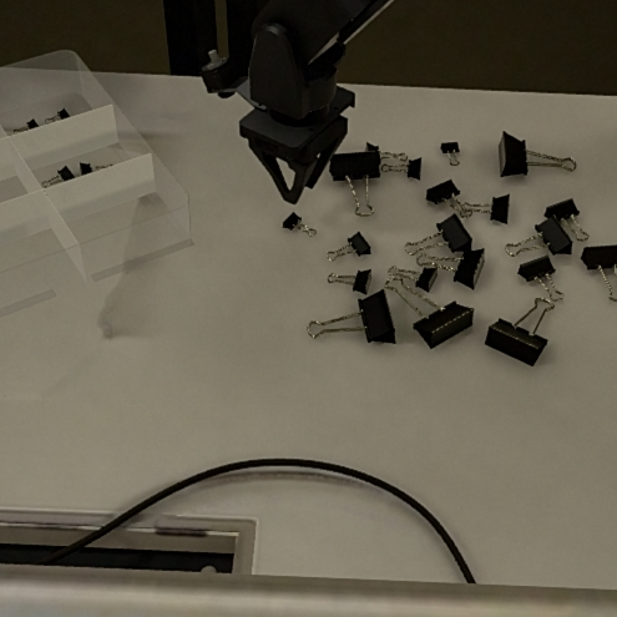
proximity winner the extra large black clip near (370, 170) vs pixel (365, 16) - Pixel (365, 16)
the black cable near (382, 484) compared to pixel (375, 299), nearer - The black cable near (382, 484)
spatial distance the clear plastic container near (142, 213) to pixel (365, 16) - 340 millimeters
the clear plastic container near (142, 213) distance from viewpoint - 1066 millimeters
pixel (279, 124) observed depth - 946 millimeters
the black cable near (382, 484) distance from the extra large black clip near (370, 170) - 399 millimeters
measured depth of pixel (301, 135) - 935 millimeters
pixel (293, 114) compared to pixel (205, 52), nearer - Pixel (293, 114)
